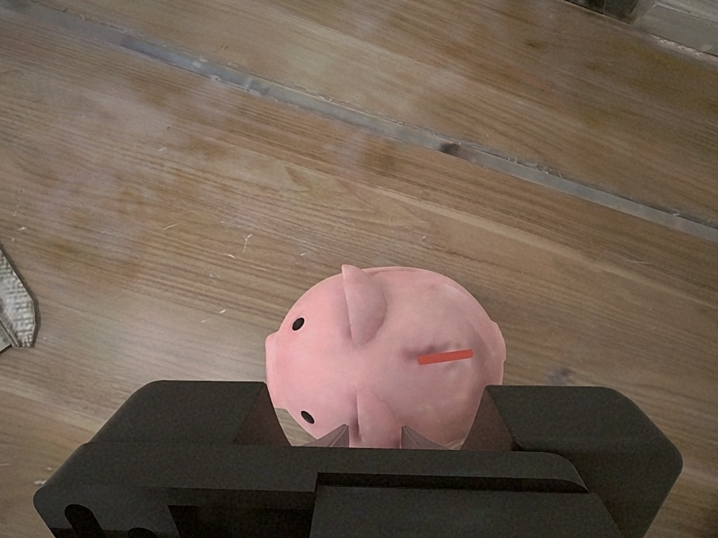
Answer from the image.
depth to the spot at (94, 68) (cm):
33.1
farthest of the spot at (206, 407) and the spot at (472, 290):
spot at (472, 290)
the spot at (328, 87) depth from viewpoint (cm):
35.5
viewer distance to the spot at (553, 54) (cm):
39.7
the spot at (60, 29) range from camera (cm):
33.6
